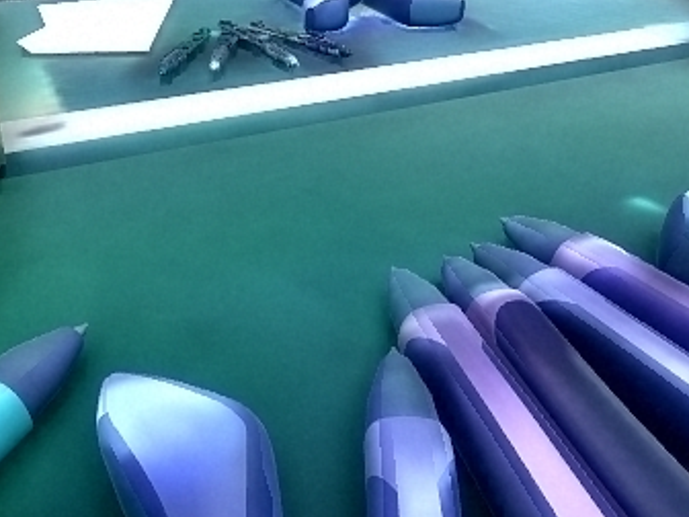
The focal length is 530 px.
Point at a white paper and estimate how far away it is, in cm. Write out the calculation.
Position in the image: (132, 23)
Opposite edges: (31, 34), (161, 21)
Span in the image = sqrt((161 - 31)**2 + (34 - 21)**2) = 131 px
Real span ~ 9.1 cm
Depth = focal length * real span / span in the image = 530 * 9.1 / 131 = 36.8 cm
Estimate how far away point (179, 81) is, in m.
0.309
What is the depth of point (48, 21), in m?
0.390
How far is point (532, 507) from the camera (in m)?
0.101
